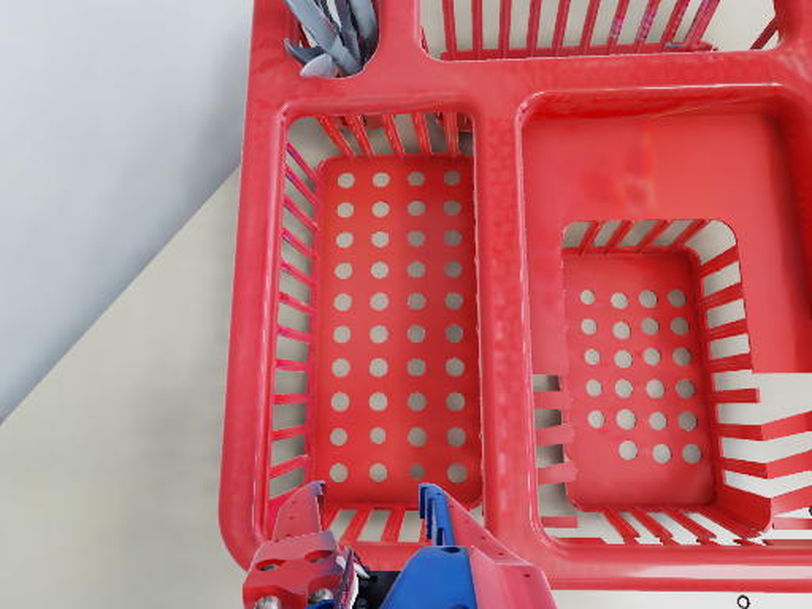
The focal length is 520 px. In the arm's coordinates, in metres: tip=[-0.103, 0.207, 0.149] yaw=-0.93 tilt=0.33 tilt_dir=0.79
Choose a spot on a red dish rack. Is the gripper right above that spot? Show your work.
Red dish rack: pixel (749, 176)
Going straight down, the gripper lands at: (392, 464)
Offset right in the picture ≈ 0.171 m
Offset up in the picture ≈ 0.138 m
Picture right, in the arm's axes = (cos(yaw), sin(yaw)) = (cos(-0.93), sin(-0.93)) = (0.598, -0.802)
Picture up, in the arm's axes = (-sin(yaw), cos(yaw)) = (0.802, 0.598)
Move = offset right × picture right + offset up × picture up = 0.171 × (0.598, -0.802) + 0.138 × (0.802, 0.598) = (0.213, -0.055) m
Goal = tip + move = (-0.103, 0.207) + (0.213, -0.055) = (0.110, 0.152) m
Length of the move = √(0.213² + (-0.055)²) = 0.220 m
Lined up (within 0.02 m)? 0.220 ≥ 0.02, so no
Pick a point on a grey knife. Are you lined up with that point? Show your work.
Grey knife: pixel (308, 10)
Going straight down, the gripper lands at: (392, 464)
Offset right in the picture ≈ -0.035 m
Offset up in the picture ≈ 0.209 m
Picture right, in the arm's axes = (cos(yaw), sin(yaw)) = (cos(-0.93), sin(-0.93)) = (0.598, -0.802)
Picture up, in the arm's axes = (-sin(yaw), cos(yaw)) = (0.802, 0.598)
Move = offset right × picture right + offset up × picture up = -0.035 × (0.598, -0.802) + 0.209 × (0.802, 0.598) = (0.147, 0.153) m
Goal = tip + move = (-0.103, 0.207) + (0.147, 0.153) = (0.044, 0.360) m
Length of the move = √(0.147² + 0.153²) = 0.212 m
Lined up (within 0.02 m)? 0.212 ≥ 0.02, so no
